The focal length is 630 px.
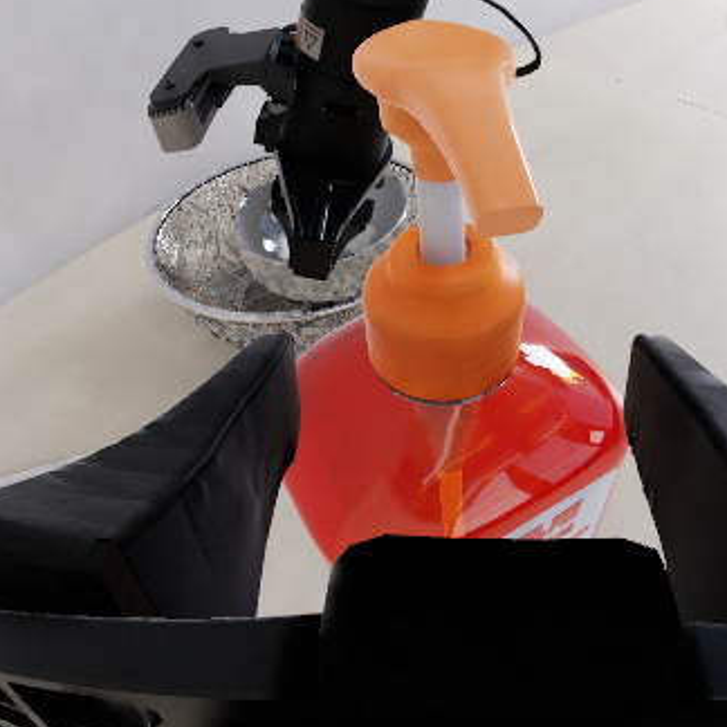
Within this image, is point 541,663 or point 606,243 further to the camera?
point 606,243

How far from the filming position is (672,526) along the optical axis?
94mm

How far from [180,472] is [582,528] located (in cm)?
13.0

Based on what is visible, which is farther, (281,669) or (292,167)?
(292,167)

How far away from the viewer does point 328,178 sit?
0.981 feet

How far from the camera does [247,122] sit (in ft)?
2.046

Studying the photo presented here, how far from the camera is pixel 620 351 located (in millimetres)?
415

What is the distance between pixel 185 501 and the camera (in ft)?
0.250

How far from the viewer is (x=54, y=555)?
0.057 metres

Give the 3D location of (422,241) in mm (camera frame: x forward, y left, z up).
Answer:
(122, -12, 24)

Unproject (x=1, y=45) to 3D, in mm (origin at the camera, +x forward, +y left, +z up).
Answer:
(409, 310, 238)

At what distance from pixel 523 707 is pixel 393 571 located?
1.4cm

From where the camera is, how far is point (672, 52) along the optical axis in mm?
821

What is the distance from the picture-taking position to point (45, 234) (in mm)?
533

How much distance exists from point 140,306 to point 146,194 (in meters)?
0.146

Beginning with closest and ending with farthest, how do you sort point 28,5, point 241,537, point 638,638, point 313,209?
point 638,638
point 241,537
point 313,209
point 28,5

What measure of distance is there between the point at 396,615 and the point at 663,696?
0.020 metres
